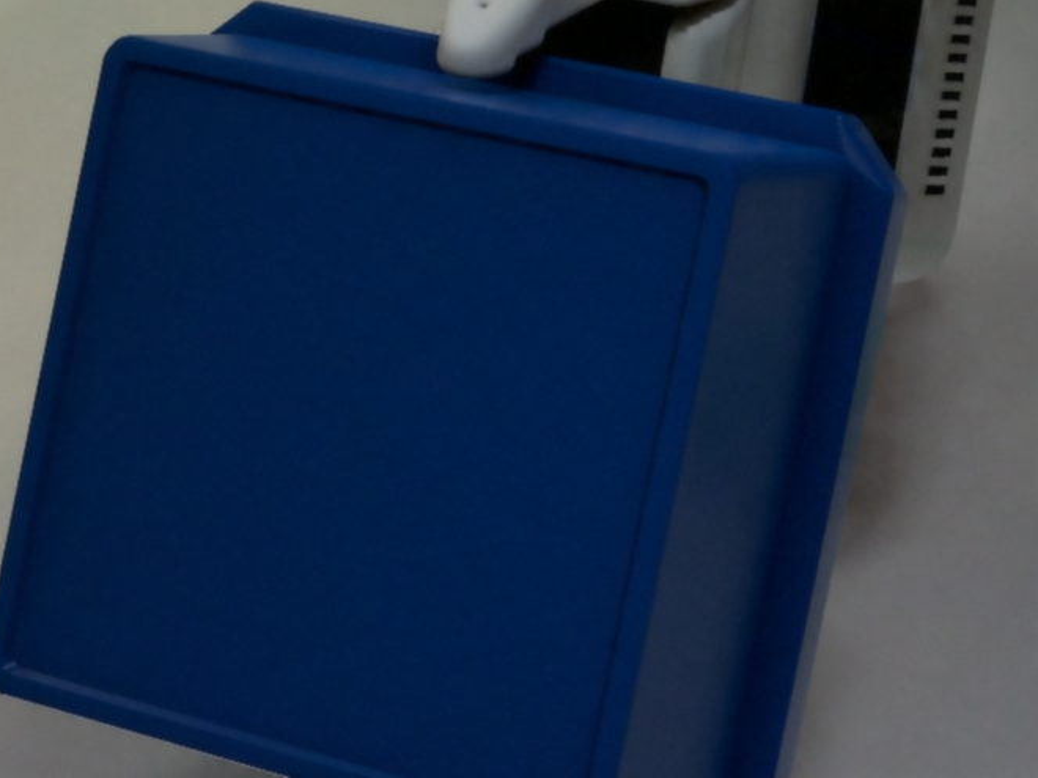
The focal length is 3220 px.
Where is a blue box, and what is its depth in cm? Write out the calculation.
Pixel: (373, 392)
Endpoints: (45, 340), (845, 501)
Size in pixels = sqrt((845 - 45)**2 + (501 - 340)**2) = 816 px
Physical size ~ 11.5 cm
Distance = focal length * physical size / size in pixels = 3220 * 11.5 / 816 = 45.4 cm
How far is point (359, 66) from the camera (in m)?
0.463
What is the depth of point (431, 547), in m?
0.429
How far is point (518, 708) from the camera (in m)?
0.423
